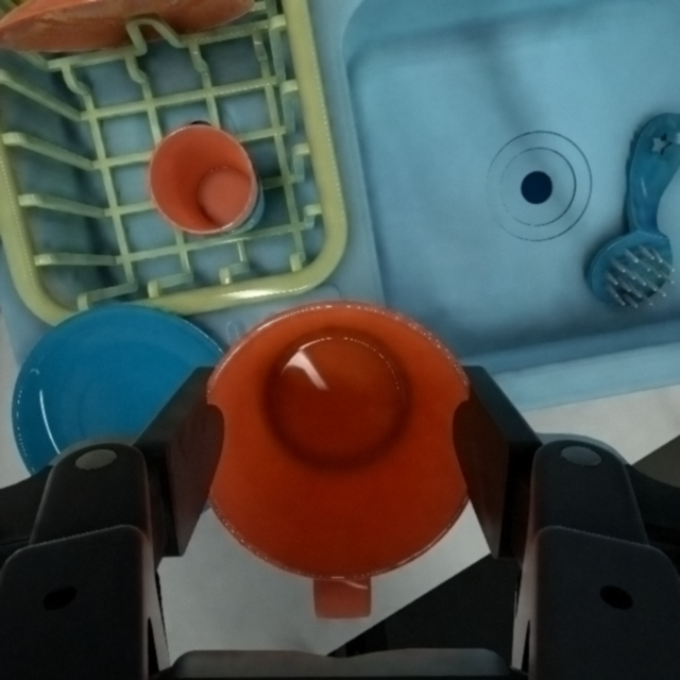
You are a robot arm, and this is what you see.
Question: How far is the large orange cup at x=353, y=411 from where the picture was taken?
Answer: approx. 14.0 centimeters

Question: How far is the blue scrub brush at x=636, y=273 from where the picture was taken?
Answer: approx. 26.5 centimeters

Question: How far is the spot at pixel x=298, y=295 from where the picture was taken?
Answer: approx. 21.5 centimeters

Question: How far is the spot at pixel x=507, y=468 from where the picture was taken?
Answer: approx. 7.7 centimeters

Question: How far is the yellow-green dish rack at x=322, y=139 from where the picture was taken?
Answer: approx. 20.2 centimeters

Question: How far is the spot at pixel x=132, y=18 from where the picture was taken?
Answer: approx. 21.1 centimeters

